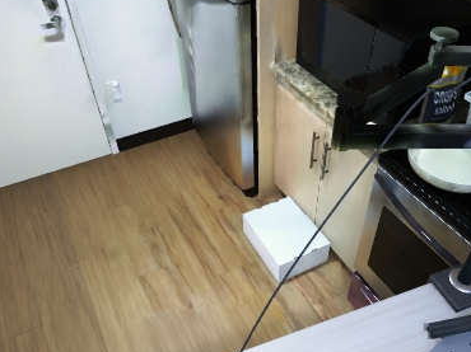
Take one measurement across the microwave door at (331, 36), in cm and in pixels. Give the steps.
True size ≈ 33.7 cm
Edge pixels: (320, 81), (341, 3)
Apparent size = √((341 - 320)² + (81 - 3)²) = 81 px
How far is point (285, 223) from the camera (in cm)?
227.0
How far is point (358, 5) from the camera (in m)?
1.619
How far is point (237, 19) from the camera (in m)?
1.845
